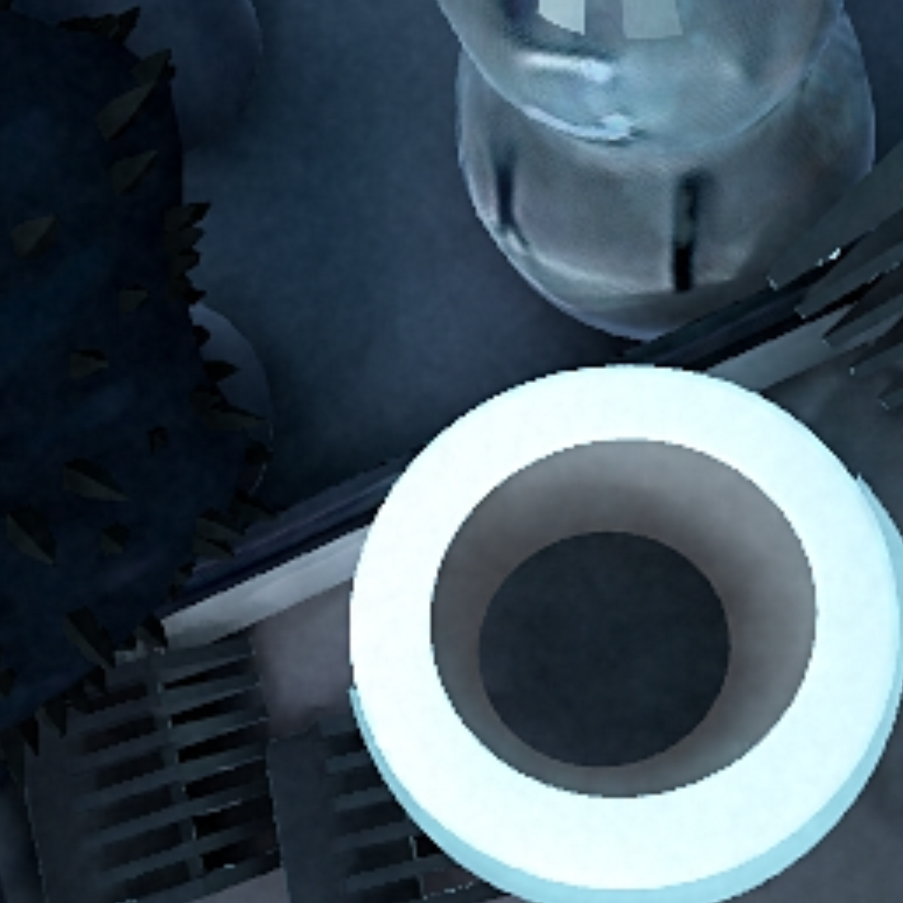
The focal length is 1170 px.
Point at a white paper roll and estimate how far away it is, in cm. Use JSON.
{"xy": [740, 509], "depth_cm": 16.6}
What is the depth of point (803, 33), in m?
0.16
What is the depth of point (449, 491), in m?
0.15
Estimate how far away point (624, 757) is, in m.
0.22
